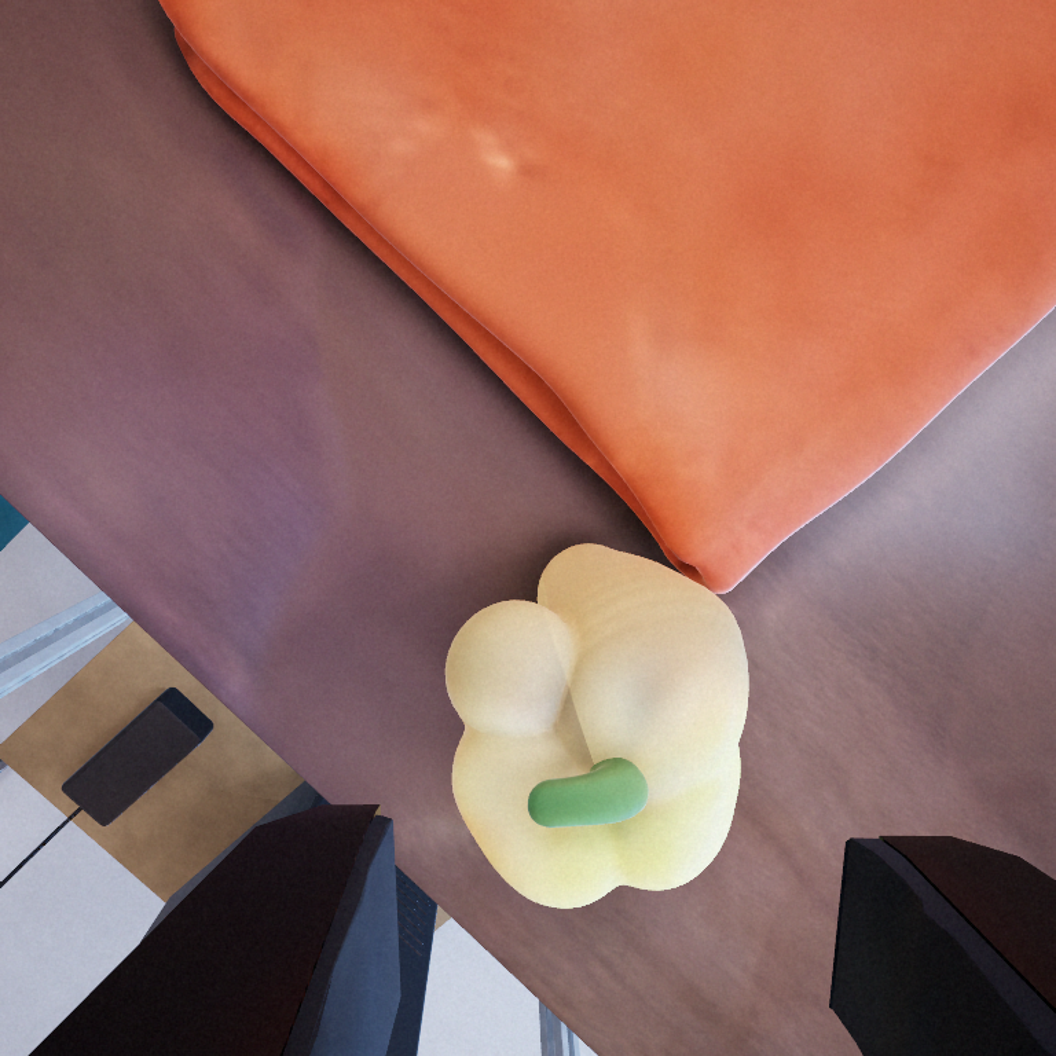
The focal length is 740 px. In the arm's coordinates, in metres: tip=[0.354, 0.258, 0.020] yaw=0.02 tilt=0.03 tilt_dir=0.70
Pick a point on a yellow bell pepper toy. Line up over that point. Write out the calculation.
Yellow bell pepper toy: pixel (608, 668)
Going straight down, the gripper lands at: (594, 787)
Gap right in the image ≈ 0.001 m
Gap up in the image ≈ 0.018 m
Image right, in the arm's axes = (cos(yaw), sin(yaw)) = (cos(0.02), sin(0.02)) = (1.000, 0.020)
Image up, in the arm's axes = (-sin(yaw), cos(yaw)) = (-0.020, 1.000)
Move = gap right × image right + gap up × image up = 0.001 × (1.000, 0.020) + 0.018 × (-0.020, 1.000) = (0.001, 0.018) m
Goal = tip + move = (0.354, 0.258) + (0.001, 0.018) = (0.355, 0.276) m
Length of the move = √(0.001² + 0.018²) = 0.018 m
Lined up to begin with (within 0.02 m)? 0.018 < 0.02, so yes
